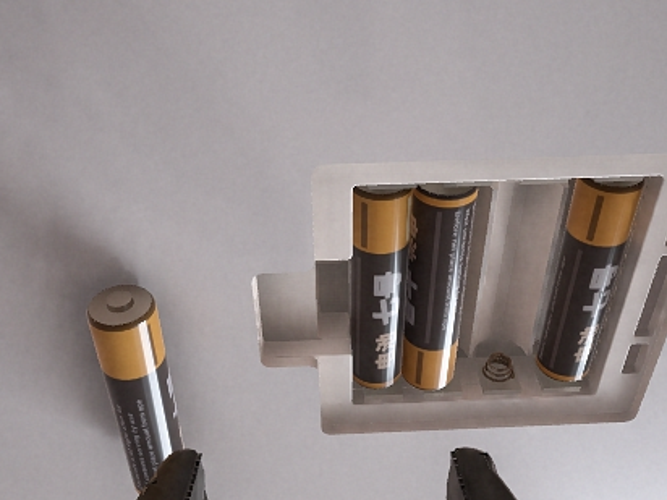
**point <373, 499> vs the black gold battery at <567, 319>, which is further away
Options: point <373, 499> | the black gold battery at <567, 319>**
point <373, 499>

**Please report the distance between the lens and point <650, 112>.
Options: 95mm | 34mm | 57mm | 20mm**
95mm

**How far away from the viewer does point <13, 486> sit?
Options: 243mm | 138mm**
138mm

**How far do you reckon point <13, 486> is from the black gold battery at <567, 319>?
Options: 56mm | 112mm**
112mm

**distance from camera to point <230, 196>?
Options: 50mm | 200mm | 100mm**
100mm

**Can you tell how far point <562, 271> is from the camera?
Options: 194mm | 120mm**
120mm

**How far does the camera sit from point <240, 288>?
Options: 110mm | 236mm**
110mm

